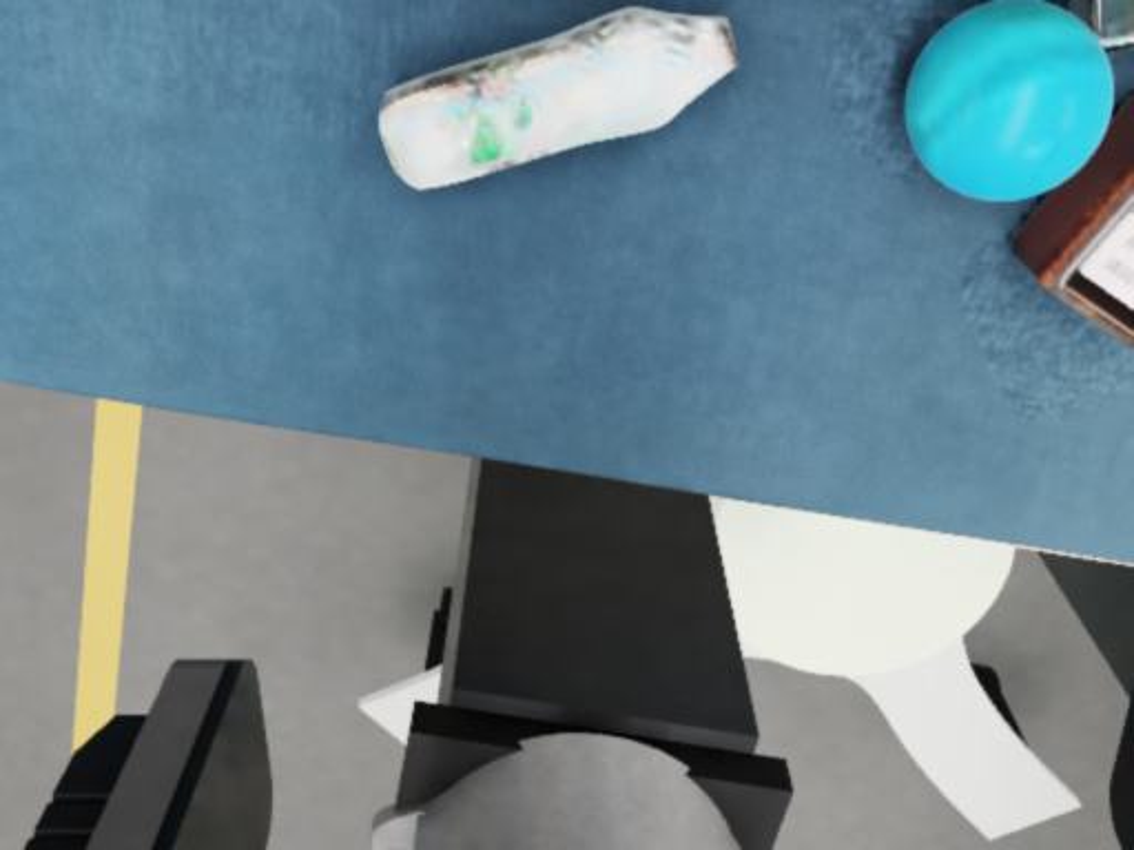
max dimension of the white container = 12 cm
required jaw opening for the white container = 4 cm
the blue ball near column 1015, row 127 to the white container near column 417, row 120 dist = 19 cm
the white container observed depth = 41 cm
